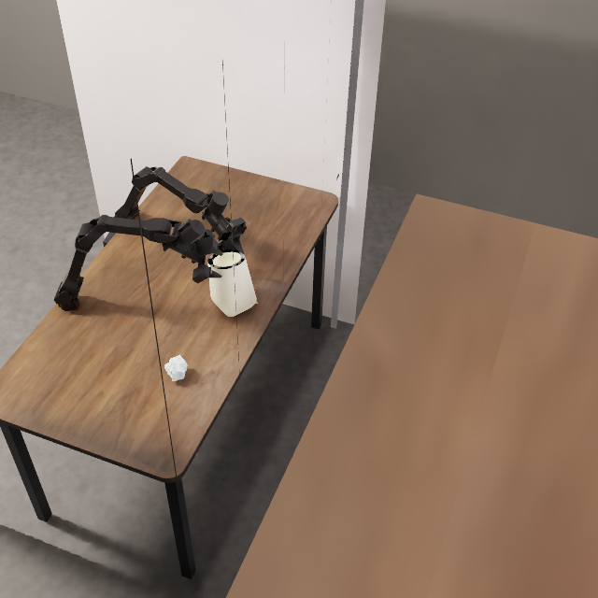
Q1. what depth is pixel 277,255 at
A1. 10.1 feet

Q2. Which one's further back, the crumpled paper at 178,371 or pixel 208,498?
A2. pixel 208,498

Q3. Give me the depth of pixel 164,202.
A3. 10.8 feet

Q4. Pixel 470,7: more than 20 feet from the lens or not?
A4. no

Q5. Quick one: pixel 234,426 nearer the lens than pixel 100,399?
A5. no

